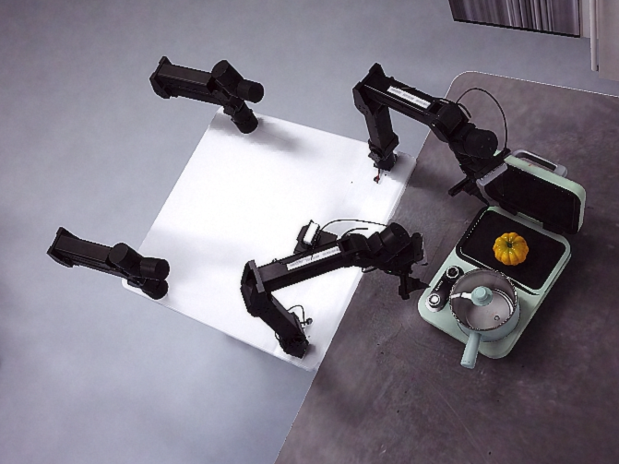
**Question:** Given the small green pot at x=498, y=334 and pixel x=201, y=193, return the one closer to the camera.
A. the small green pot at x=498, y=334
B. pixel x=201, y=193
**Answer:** A. the small green pot at x=498, y=334

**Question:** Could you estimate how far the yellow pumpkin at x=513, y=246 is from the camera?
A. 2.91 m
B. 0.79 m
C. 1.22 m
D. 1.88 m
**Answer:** D. 1.88 m

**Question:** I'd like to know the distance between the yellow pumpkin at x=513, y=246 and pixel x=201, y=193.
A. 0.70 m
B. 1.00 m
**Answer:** B. 1.00 m

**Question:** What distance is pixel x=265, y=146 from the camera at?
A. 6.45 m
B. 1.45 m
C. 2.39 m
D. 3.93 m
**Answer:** C. 2.39 m

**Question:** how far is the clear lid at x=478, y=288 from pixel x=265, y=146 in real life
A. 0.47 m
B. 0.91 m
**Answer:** B. 0.91 m

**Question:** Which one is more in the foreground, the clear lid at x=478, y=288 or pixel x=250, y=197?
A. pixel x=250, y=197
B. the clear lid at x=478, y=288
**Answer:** B. the clear lid at x=478, y=288

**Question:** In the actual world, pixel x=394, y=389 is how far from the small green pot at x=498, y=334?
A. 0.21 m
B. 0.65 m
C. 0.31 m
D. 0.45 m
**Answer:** C. 0.31 m

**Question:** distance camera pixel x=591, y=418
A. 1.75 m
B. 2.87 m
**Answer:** A. 1.75 m

